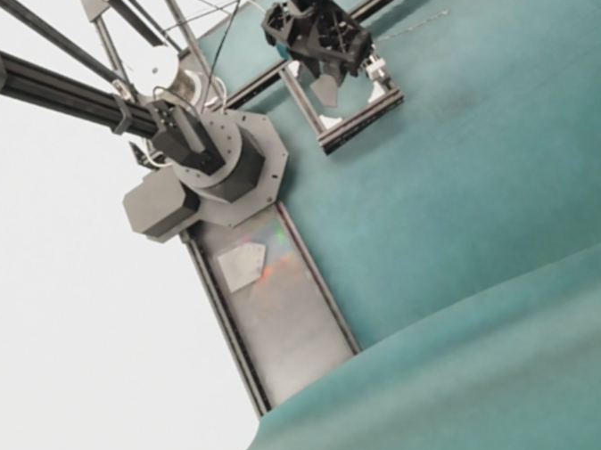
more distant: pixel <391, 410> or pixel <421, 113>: Pixel <421, 113>.
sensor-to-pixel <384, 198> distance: 552 millimeters.
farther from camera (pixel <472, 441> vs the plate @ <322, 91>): The plate @ <322, 91>.
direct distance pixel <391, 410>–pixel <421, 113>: 442 millimeters.
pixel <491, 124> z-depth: 523 millimeters.
